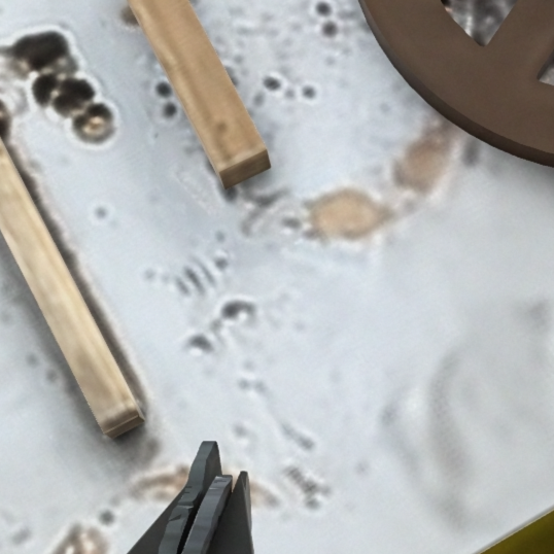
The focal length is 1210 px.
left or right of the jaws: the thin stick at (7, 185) left
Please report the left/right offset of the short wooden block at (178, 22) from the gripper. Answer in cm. 3 cm to the left
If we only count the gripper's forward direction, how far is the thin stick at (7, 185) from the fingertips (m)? 0.17 m
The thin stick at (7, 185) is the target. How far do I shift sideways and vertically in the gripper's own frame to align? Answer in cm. 7 cm to the left / 3 cm down
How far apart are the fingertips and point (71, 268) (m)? 0.18 m
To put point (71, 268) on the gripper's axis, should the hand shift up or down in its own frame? down
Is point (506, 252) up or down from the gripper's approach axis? down
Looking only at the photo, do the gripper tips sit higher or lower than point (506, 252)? lower
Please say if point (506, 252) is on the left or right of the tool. right
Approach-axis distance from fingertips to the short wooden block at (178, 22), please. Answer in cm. 19 cm
